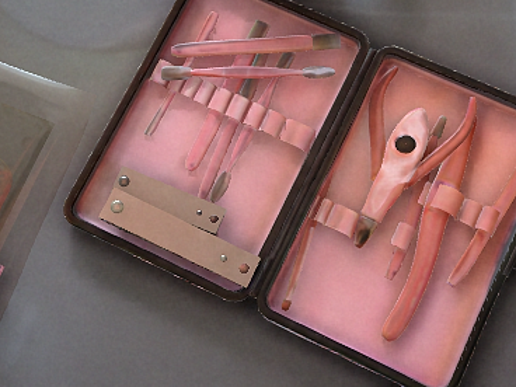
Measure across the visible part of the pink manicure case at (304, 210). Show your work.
Actual span ~ 14.4 cm
Edge pixels: (258, 307), (384, 46)
Span in pixels = sqrt((384 - 258)**2 + (307 - 46)**2) = 290 px
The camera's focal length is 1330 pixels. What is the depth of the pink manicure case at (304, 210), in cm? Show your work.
Distance = focal length * actual span / span in pixels = 1330 * 14.4 / 290 = 66.0 cm
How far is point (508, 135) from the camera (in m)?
0.657
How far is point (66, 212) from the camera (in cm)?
64.6
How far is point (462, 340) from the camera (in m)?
0.622
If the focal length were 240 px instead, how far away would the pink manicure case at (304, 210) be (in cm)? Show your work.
Distance = focal length * actual span / span in pixels = 240 * 14.4 / 290 = 11.9 cm
